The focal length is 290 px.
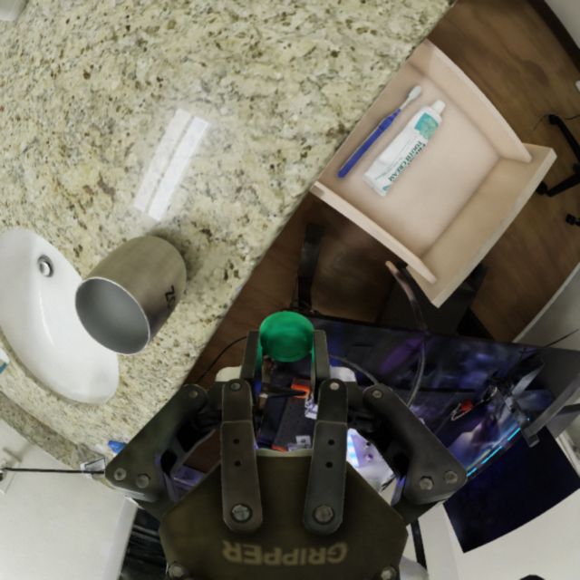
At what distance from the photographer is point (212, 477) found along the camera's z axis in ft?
0.276

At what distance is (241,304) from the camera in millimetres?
1312

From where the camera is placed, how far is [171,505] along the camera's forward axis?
7.7 centimetres

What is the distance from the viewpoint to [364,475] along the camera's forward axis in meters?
0.457

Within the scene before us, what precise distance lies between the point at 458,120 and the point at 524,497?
808 millimetres

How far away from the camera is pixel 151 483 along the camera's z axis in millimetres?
76

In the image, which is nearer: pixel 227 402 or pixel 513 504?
pixel 227 402

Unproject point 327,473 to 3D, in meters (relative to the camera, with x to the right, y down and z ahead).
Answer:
(0.012, 0.060, 0.080)

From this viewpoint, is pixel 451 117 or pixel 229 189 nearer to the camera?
pixel 229 189

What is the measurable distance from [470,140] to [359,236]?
0.798m

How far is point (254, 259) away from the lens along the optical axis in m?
0.298

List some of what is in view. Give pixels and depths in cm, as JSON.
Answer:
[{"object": "green round cap", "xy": [278, 329], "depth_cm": 15.2}, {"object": "office chair", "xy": [568, 136], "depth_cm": 72.4}, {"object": "silver metal cup", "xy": [125, 281], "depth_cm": 19.4}]

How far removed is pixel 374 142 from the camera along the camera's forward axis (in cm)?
35.6

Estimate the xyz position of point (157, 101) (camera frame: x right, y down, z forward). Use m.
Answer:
(-0.127, -0.180, 0.214)

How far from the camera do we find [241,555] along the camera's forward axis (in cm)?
5.9

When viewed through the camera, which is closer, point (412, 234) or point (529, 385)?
point (412, 234)

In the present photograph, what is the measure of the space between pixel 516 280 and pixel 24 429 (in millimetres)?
2144

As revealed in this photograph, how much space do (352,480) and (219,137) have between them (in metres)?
0.272
